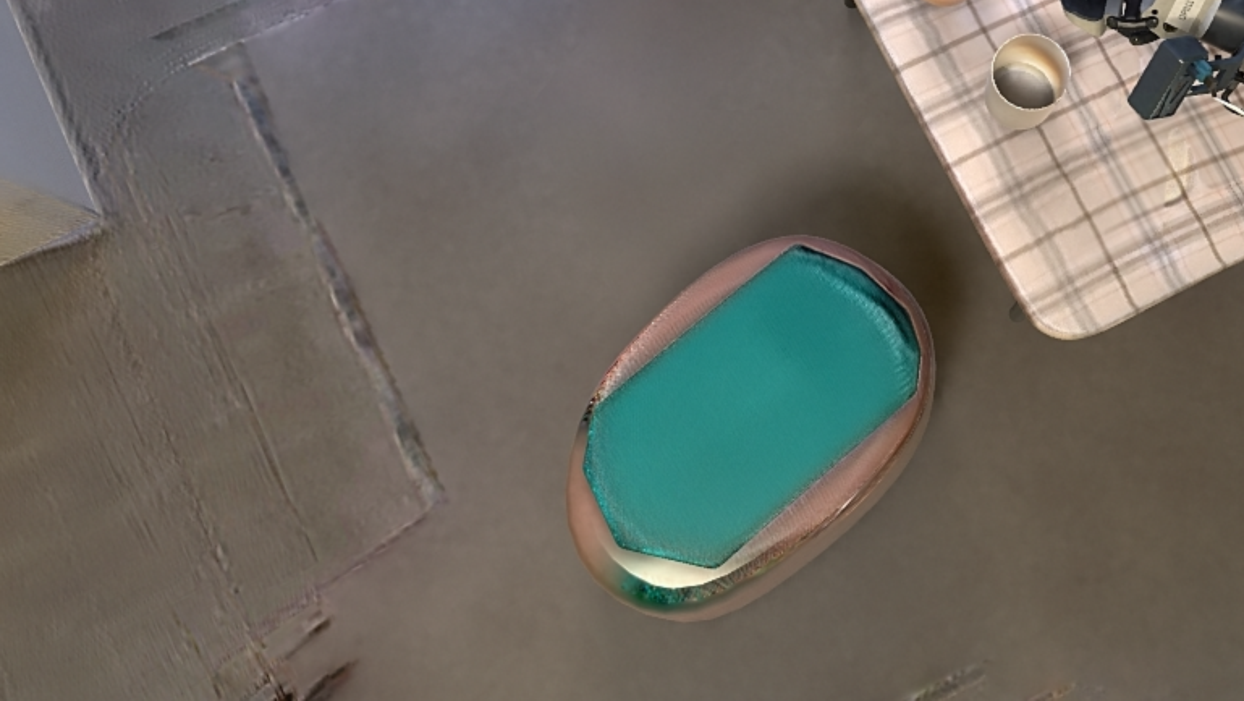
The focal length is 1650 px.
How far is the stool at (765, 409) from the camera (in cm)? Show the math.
Real span ≈ 41.2 cm
Edges: (594, 581), (896, 279)
Span in the image = sqrt((896 - 594)^2 + (581 - 279)^2) = 427 px
Depth = focal length * real span / span in the image = 1650 * 41.2 / 427 = 159.2 cm
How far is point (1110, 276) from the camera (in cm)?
158.2
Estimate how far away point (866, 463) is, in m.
1.599
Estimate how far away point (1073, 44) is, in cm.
162.6
